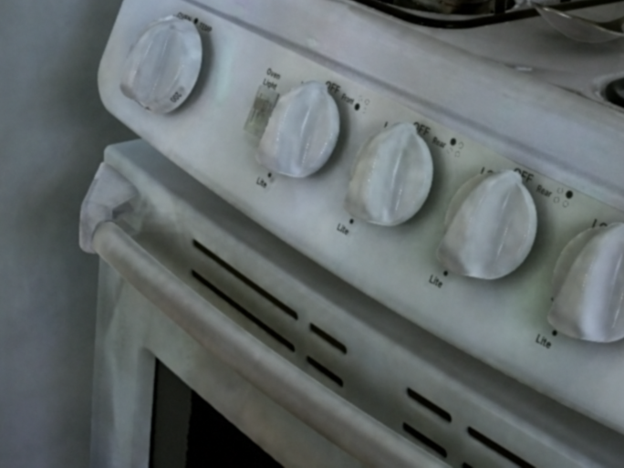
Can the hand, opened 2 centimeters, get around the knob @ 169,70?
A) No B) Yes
A)
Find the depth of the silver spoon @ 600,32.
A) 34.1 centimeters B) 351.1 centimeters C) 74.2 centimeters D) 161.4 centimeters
C)
